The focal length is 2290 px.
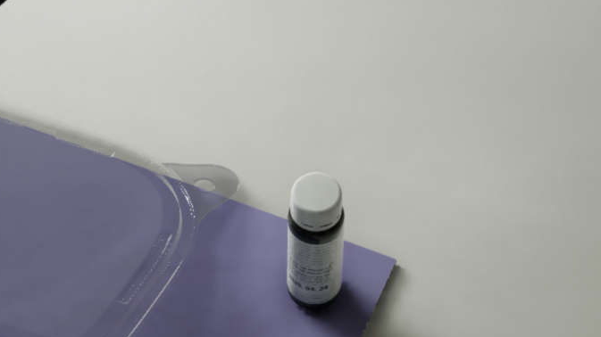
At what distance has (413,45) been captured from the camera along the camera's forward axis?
108.6cm

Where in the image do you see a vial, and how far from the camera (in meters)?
(308, 259), 0.965 meters

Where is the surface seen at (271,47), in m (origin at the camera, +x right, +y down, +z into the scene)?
(-0.014, -0.057, 1.084)

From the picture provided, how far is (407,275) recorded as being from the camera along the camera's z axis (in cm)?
101.5

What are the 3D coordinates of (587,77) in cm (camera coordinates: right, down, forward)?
(13.5, -4.3, 107.7)

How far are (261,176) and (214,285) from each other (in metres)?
0.06

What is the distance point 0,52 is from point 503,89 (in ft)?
0.78

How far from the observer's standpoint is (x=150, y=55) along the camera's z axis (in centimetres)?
108.1

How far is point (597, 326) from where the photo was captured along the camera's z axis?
3.287ft

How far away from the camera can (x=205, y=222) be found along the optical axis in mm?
1026

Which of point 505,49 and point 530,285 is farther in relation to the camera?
point 505,49

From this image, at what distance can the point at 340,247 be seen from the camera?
968mm

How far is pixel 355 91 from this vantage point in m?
1.07

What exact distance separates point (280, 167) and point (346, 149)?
32 mm

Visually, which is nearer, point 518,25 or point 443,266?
point 443,266

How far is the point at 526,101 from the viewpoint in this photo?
1069mm

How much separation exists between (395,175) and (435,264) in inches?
1.98

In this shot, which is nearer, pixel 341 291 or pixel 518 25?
pixel 341 291
